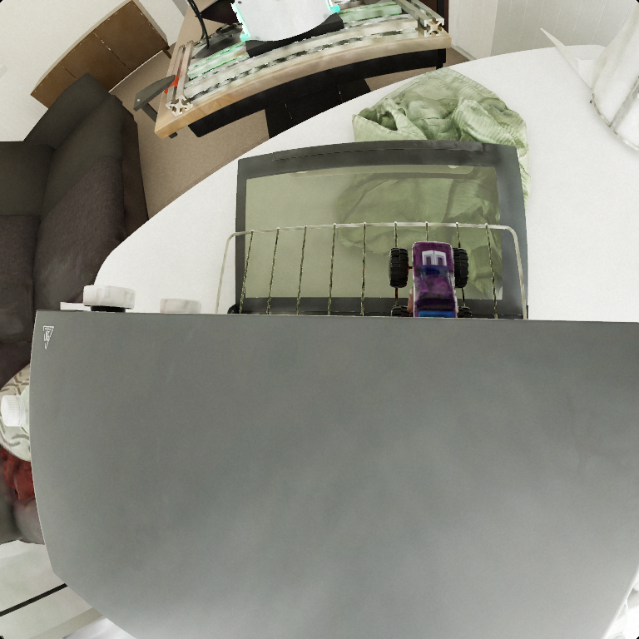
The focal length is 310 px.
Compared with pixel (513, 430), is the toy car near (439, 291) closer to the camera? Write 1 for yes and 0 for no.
0
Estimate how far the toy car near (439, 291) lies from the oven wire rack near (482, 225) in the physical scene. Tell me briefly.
Approximately 9.6 centimetres.
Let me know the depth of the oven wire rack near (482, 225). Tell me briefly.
Close to 20.6 centimetres.
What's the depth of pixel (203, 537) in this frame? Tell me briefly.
Somewhere near 9.3 centimetres.
